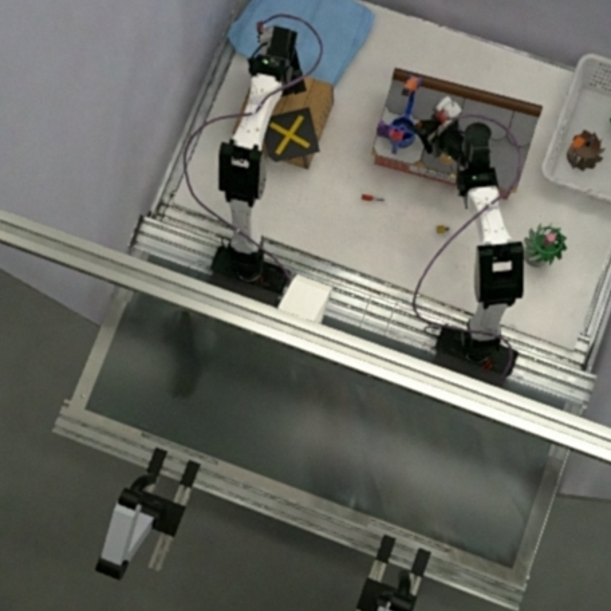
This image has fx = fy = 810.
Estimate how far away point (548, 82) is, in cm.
213.9
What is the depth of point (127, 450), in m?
2.05
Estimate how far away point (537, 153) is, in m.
2.11
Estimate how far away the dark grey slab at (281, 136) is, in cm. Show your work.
Physical size ≈ 13.1 cm
Edges: (263, 141), (314, 129)
Size in the image = √((314 - 263)² + (141 - 129)²) = 52 px
Distance = focal length × physical size / size in the image = 810 × 13.1 / 52 = 204.1 cm
